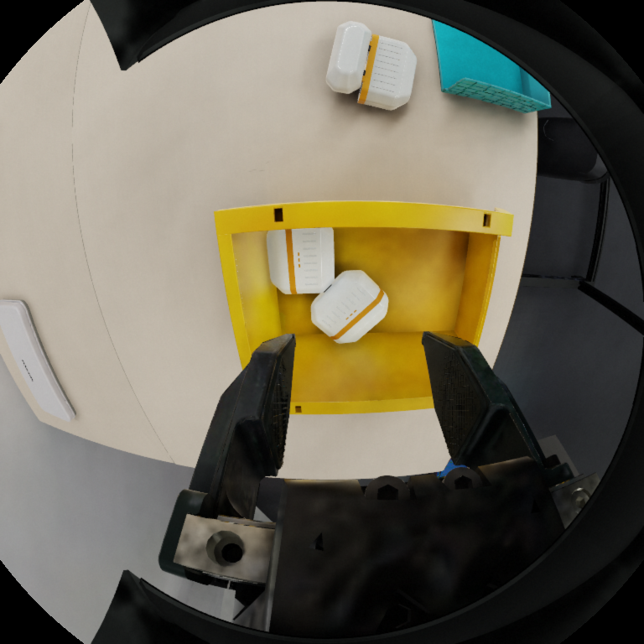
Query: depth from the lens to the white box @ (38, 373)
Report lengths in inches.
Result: I'd estimate 9.6 inches.
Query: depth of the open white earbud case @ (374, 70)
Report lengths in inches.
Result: I'd estimate 4.5 inches.
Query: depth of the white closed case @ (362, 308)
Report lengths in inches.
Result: I'd estimate 7.3 inches.
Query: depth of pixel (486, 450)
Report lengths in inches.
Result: I'd estimate 2.4 inches.
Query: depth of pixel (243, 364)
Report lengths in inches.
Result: I'd estimate 5.7 inches.
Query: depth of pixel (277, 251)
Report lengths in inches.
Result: I'd estimate 6.6 inches.
